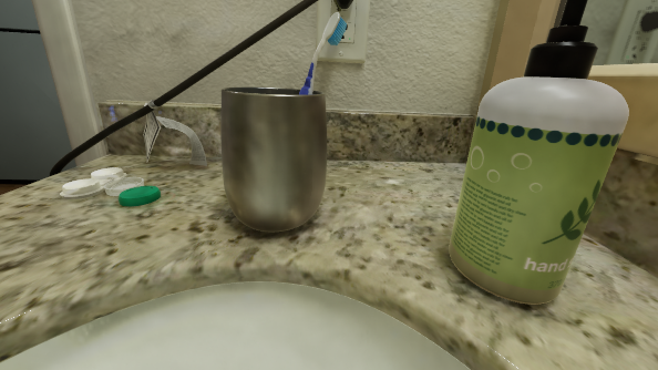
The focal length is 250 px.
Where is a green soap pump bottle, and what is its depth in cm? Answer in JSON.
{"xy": [558, 146], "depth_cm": 12.1}
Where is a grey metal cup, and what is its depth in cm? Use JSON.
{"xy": [292, 154], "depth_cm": 17.8}
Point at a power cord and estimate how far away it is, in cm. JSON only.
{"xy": [64, 160], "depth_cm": 30.3}
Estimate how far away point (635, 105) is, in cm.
19.1
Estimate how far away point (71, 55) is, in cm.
33.5
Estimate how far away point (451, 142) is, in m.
0.40
